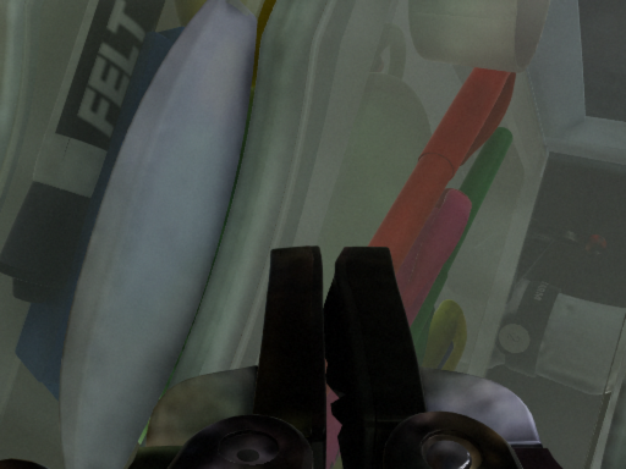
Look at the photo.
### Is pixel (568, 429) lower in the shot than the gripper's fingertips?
Yes.

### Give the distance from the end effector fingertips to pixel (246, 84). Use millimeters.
Looks like 42 mm.

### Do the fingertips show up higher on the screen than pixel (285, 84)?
No.

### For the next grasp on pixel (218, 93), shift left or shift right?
I'm going with left.

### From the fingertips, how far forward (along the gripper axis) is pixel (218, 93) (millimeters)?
Close to 26 mm.

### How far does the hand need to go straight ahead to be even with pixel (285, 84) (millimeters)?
29 mm.

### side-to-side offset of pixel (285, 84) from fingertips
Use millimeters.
6 mm to the left, more or less.

